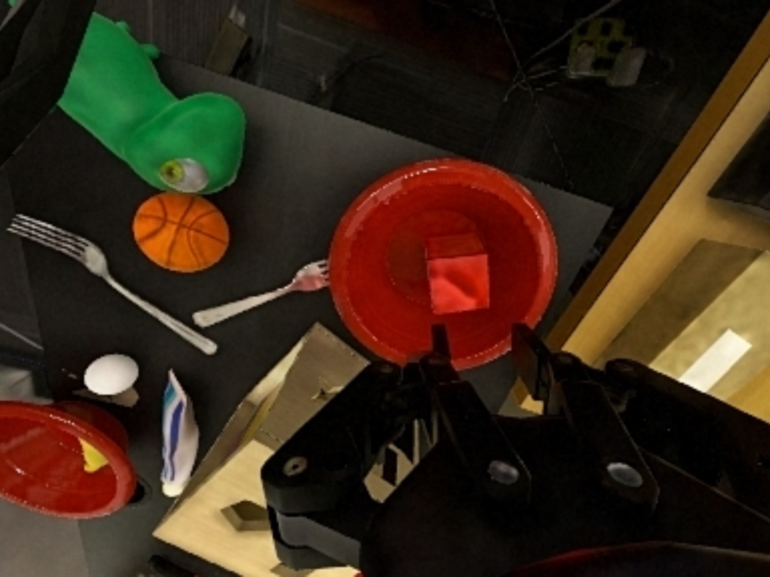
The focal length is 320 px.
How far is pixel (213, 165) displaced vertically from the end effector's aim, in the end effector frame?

up by 0.094 meters

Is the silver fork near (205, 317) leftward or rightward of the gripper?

left

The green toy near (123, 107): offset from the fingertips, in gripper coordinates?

left by 0.216 meters; up by 0.127 meters; forward by 0.060 meters

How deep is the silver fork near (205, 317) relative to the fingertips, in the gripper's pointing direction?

~0.135 meters

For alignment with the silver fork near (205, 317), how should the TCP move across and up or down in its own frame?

left by 0.244 meters; down by 0.043 meters

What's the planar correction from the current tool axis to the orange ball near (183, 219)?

left by 0.200 meters; up by 0.057 meters

